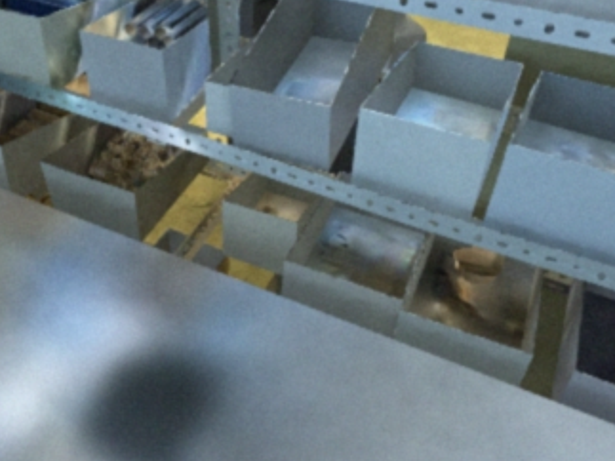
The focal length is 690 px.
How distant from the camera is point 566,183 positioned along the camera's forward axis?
0.744m

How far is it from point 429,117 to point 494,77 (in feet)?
0.343

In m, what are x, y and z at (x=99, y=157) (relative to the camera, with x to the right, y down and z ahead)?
(-0.400, -0.141, 1.278)

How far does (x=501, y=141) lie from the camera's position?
3.726 ft

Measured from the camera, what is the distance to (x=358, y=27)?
103.9 centimetres

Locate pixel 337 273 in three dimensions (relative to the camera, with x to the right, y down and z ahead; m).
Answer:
(0.046, 0.067, 1.134)

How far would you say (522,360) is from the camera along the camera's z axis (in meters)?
0.924

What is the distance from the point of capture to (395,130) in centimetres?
79.1

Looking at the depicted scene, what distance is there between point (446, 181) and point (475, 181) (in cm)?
3.2

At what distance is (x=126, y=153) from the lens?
4.118 feet

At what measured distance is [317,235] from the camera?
117.0 centimetres

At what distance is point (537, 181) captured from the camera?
756 mm

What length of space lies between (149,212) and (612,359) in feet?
2.419

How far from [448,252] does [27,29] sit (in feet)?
2.463

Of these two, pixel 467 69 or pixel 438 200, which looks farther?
pixel 467 69

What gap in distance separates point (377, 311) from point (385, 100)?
295 millimetres

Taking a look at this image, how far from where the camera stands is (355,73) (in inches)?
33.95

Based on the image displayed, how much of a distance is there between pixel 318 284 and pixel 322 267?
0.469 ft

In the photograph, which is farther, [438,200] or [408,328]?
[408,328]

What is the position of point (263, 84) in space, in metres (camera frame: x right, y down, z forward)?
(-0.061, -0.200, 0.926)
